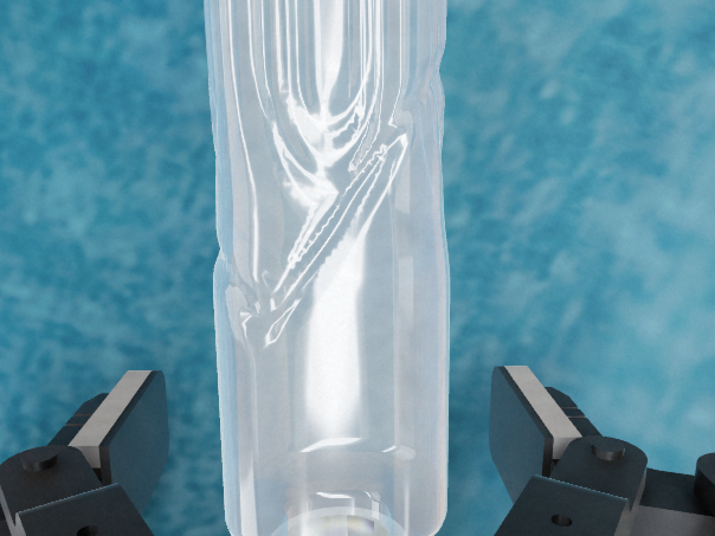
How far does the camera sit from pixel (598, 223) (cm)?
17.8 cm
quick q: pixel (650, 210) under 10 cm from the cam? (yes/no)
no
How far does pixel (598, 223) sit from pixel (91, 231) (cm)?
13.0 cm
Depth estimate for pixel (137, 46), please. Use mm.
168 mm
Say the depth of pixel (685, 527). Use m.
0.101 m
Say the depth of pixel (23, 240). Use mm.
174 mm
